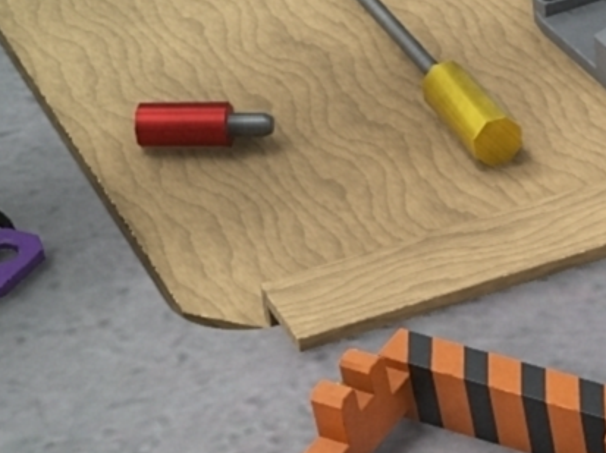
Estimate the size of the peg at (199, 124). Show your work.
Real size ≈ 4.5 cm
Edges: (135, 124), (274, 124)
Size in pixels = 274 - 135 = 139 px
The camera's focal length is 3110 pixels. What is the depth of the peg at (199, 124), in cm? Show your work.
Distance from the camera = focal length * real size / size in pixels = 3110 * 4.5 / 139 = 100.7 cm
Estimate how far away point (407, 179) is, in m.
0.98
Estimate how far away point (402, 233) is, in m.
0.95
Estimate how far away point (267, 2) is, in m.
1.08
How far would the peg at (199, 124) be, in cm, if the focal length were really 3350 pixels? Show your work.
Distance from the camera = focal length * real size / size in pixels = 3350 * 4.5 / 139 = 108.5 cm
